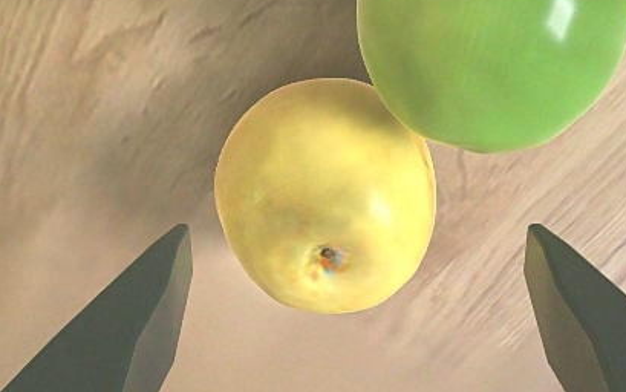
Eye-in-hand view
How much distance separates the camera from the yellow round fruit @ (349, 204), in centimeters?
24.8cm
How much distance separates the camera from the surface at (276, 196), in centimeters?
25.1cm
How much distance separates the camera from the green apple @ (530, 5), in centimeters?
20.5cm
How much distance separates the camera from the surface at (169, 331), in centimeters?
18.3cm
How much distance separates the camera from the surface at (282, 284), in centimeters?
26.6cm
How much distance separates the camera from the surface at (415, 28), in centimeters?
21.7cm
